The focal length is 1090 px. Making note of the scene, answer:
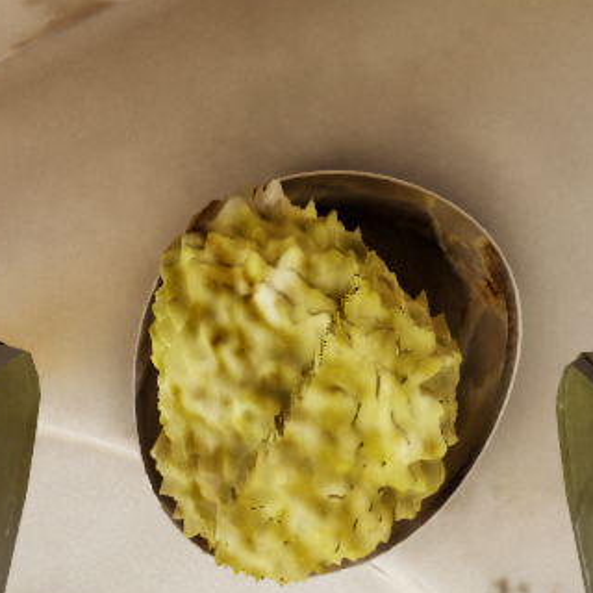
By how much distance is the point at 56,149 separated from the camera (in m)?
0.243

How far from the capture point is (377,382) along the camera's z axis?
0.215 m

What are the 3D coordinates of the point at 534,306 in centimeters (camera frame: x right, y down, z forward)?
(5.8, 0.2, 26.5)

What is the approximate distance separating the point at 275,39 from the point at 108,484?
0.499ft

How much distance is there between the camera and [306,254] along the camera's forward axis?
0.212 metres

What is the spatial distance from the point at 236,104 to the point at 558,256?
0.086 metres

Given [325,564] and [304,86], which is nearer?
[325,564]

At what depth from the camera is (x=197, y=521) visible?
0.780 feet

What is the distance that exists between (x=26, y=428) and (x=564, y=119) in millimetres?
163

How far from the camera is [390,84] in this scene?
26.0cm

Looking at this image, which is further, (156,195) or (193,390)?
(156,195)

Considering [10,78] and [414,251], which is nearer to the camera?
[10,78]

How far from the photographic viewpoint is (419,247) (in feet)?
0.845

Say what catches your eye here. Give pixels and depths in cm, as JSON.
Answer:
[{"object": "yellow scrubber", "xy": [251, 327], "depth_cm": 21.6}]

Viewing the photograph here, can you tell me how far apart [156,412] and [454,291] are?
7.6cm

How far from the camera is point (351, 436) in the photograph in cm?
21.6

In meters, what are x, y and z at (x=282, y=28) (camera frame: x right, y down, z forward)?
(-0.003, -0.059, 0.239)

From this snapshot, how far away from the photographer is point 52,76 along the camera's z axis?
0.225 meters
